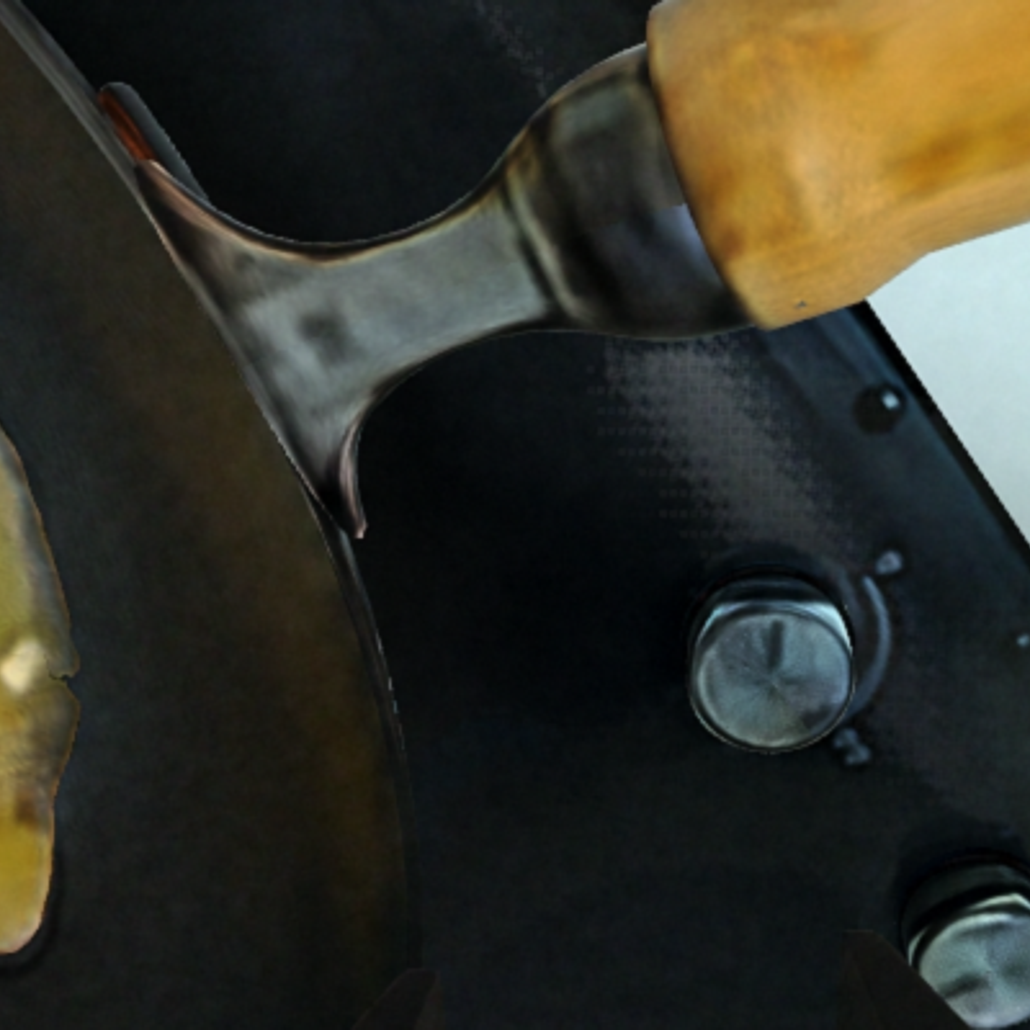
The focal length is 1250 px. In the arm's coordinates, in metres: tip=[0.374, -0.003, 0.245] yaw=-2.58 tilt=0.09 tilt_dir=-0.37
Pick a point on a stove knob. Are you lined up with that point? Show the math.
Stove knob: pixel (766, 673)
Where the gripper would land: (684, 418)
Error right in the picture ≈ 0.019 m
Error up in the picture ≈ -0.057 m
Picture right, in the arm's axes = (cos(yaw), sin(yaw)) = (cos(-2.58), sin(-2.58)) = (-0.846, -0.533)
Picture up, in the arm's axes = (-sin(yaw), cos(yaw)) = (0.533, -0.846)
Move = error right · picture right + error up · picture up = 0.019 · (-0.846, -0.533) + (-0.057) · (0.533, -0.846) = (-0.046, 0.038) m
Target = tip + move = (0.374, -0.003) + (-0.046, 0.038) = (0.328, 0.035) m
Length of the move = √((-0.046)² + 0.038²) = 0.060 m
Lined up (within 0.02 m)? 0.060 ≥ 0.02, so no
